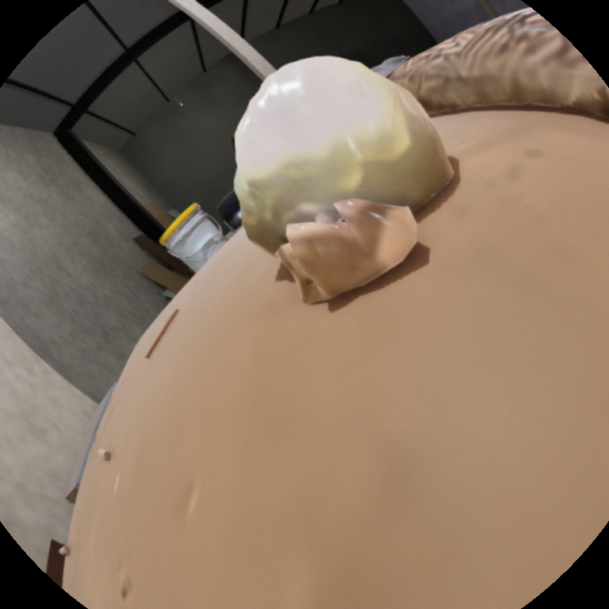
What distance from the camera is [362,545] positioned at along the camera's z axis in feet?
0.09

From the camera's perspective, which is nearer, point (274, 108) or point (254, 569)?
point (254, 569)

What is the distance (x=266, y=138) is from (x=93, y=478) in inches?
9.96

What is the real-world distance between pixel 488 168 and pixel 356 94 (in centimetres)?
5.3

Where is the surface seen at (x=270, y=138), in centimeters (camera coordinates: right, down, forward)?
(-1.2, -5.9, 7.7)

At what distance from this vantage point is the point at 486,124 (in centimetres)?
8.8

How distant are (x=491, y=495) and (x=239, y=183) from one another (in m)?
0.13

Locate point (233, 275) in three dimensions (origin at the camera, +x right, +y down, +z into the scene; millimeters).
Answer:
(-52, -21, 184)

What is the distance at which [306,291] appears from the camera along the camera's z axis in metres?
0.09

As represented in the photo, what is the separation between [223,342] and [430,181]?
0.11 meters

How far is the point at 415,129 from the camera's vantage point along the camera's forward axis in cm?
6.9

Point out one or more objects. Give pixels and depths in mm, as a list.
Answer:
- pail (183, 237): 1209 mm

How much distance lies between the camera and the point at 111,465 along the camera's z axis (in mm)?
112

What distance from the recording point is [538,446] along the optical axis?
2.0 cm

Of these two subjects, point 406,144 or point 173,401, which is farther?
point 173,401

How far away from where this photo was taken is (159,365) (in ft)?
0.55

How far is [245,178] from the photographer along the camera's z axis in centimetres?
8.7

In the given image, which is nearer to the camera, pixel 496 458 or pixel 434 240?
pixel 496 458
